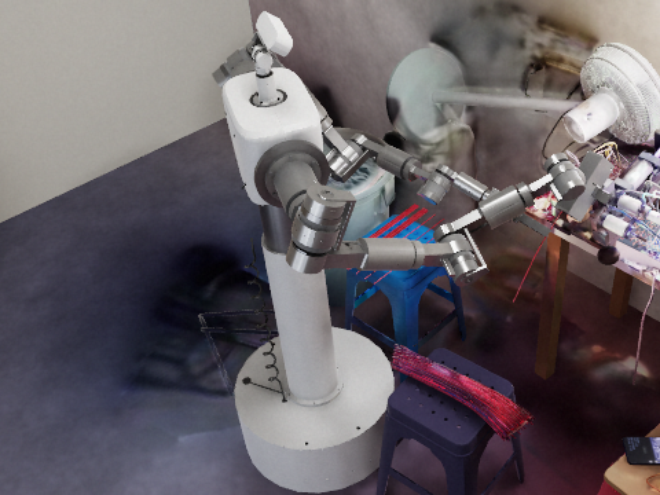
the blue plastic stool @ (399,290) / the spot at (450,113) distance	90 cm
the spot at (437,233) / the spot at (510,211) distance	18 cm
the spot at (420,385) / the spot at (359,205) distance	80 cm
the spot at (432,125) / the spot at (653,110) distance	100 cm
